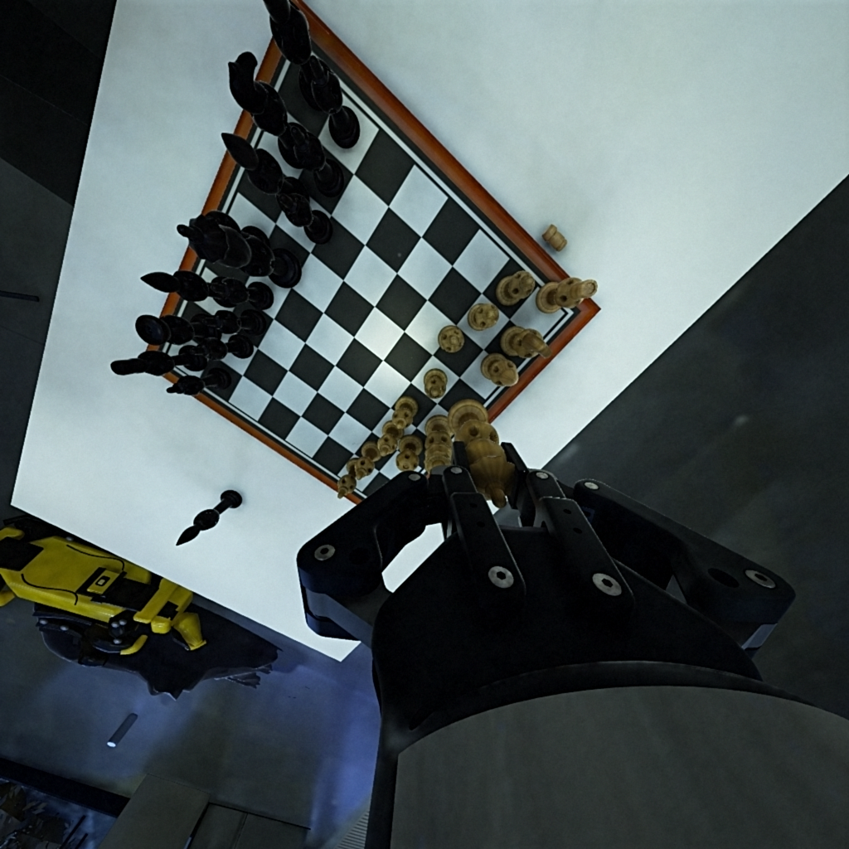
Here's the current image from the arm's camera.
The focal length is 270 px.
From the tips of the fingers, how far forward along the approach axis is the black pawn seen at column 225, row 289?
10.1 cm
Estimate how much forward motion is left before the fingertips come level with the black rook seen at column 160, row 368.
10.6 cm
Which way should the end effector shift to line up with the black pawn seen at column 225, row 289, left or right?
left
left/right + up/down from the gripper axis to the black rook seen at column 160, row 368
left by 29.8 cm, up by 3.6 cm
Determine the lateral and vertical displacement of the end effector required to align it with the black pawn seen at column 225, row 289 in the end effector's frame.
left by 21.0 cm, up by 10.4 cm
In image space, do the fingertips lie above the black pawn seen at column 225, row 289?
no
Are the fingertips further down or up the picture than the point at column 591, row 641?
up
